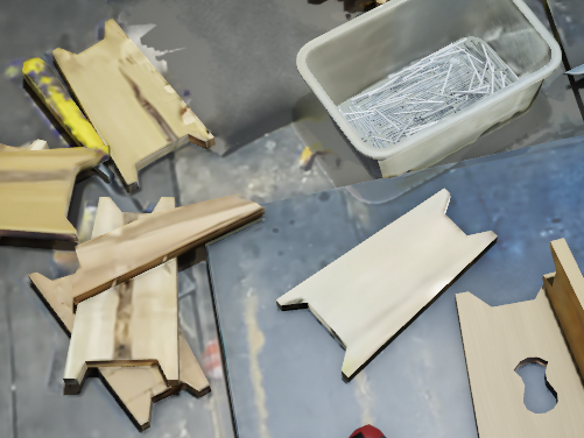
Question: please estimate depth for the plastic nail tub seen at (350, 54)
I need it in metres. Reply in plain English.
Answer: 1.087 m.

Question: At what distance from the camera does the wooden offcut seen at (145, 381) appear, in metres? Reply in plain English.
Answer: It's 0.992 m away.

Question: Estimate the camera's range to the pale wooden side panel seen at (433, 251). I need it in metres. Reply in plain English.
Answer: Maybe 1.016 m.

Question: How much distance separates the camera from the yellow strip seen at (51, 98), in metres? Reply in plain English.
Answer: Depth: 1.107 m.

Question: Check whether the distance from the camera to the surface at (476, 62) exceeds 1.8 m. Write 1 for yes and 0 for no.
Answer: 0

